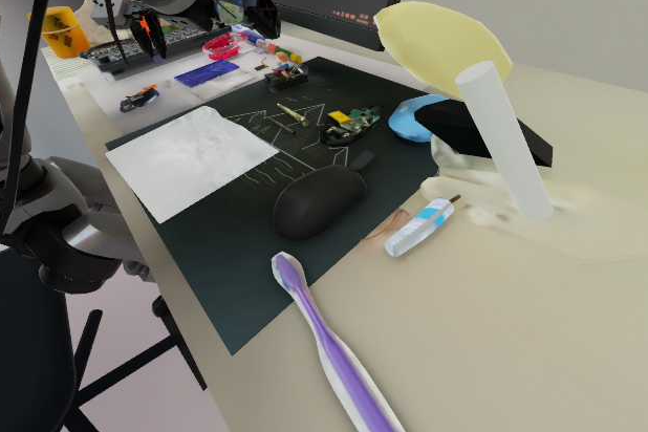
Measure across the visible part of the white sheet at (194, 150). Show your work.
Actual size: about 18.4 cm
Edge pixels: (132, 189), (238, 124)
Size in the image = sqrt((238 - 132)^2 + (189 - 124)^2) = 124 px
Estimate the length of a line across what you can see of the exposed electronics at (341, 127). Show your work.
Actual size: about 9.4 cm
Edge pixels: (318, 131), (376, 123)
Size in the image = sqrt((376 - 318)^2 + (131 - 123)^2) = 59 px
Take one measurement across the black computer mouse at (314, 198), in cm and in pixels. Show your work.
Actual size: about 6.1 cm
Edge pixels: (297, 179), (333, 221)
Size in the image = sqrt((333 - 297)^2 + (221 - 179)^2) = 55 px
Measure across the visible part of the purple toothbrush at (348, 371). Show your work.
Actual size: about 2.6 cm
Edge pixels: (330, 384), (361, 364)
Size in the image = sqrt((361 - 330)^2 + (384 - 364)^2) = 37 px
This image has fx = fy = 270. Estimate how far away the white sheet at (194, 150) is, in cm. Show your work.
Distance from the camera = focal length * actual size / size in the image = 270 * 18.4 / 124 = 40.1 cm
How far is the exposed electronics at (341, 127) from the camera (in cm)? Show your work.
Distance from the camera = focal length * actual size / size in the image = 270 * 9.4 / 59 = 43.0 cm
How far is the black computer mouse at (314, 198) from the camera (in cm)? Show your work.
Distance from the camera = focal length * actual size / size in the image = 270 * 6.1 / 55 = 29.9 cm
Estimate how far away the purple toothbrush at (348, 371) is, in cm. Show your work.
Distance from the camera = focal length * actual size / size in the image = 270 * 2.6 / 37 = 19.0 cm
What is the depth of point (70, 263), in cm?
38.3
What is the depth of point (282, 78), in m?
0.542
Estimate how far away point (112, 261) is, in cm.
41.6
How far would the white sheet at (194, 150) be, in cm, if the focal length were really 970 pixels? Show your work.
Distance from the camera = focal length * actual size / size in the image = 970 * 18.4 / 124 = 143.9 cm
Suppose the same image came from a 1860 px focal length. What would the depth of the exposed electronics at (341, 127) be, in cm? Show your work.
Distance from the camera = focal length * actual size / size in the image = 1860 * 9.4 / 59 = 296.3 cm
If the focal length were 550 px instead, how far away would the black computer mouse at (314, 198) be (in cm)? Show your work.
Distance from the camera = focal length * actual size / size in the image = 550 * 6.1 / 55 = 61.0 cm
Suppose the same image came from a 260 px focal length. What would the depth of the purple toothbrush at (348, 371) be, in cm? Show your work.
Distance from the camera = focal length * actual size / size in the image = 260 * 2.6 / 37 = 18.3 cm
